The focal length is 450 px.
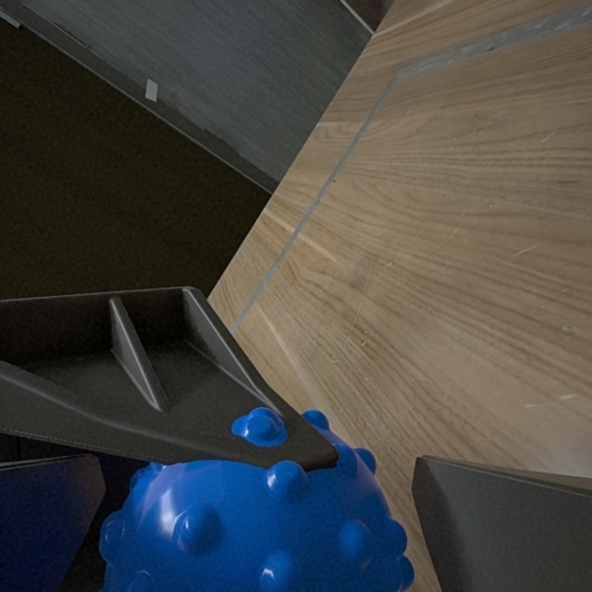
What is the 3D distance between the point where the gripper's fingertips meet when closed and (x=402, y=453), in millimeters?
188

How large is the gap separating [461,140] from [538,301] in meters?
0.195

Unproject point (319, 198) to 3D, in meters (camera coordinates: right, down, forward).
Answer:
(0.032, -0.130, 0.600)

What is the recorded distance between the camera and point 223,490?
0.075 m

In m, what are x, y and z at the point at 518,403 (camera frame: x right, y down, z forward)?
(0.112, 0.054, 0.226)

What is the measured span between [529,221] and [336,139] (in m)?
0.434

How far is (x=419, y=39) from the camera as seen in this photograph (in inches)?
22.74

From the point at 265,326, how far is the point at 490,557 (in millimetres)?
480

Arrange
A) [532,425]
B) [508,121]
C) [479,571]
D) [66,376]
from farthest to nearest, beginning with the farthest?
[508,121]
[532,425]
[66,376]
[479,571]

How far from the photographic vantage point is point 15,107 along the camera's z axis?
1.654 metres

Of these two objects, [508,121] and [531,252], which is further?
[508,121]

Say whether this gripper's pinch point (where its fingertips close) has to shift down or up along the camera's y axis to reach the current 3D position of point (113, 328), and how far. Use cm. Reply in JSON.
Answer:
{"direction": "up", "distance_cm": 3.3}

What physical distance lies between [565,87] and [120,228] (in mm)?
1804

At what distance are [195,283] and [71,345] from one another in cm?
195.9

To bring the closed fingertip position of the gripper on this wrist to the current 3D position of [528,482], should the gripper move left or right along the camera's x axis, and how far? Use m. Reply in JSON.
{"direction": "right", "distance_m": 0.039}

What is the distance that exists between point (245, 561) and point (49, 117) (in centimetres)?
200.1

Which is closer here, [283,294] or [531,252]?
[531,252]

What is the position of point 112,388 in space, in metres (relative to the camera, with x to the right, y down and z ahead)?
(-0.042, 0.022, 0.104)

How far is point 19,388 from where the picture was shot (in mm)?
89

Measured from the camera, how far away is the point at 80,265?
1.877 metres

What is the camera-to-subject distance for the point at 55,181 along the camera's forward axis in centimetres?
174.1

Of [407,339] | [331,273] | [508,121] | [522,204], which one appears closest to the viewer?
[522,204]

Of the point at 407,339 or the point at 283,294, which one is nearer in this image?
the point at 407,339

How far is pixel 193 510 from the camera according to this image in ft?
0.235

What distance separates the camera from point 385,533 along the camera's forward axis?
8.2 cm

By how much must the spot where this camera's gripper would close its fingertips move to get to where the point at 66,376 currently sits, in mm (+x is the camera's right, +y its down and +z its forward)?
(-47, -22, 3)

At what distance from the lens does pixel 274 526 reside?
0.071 metres
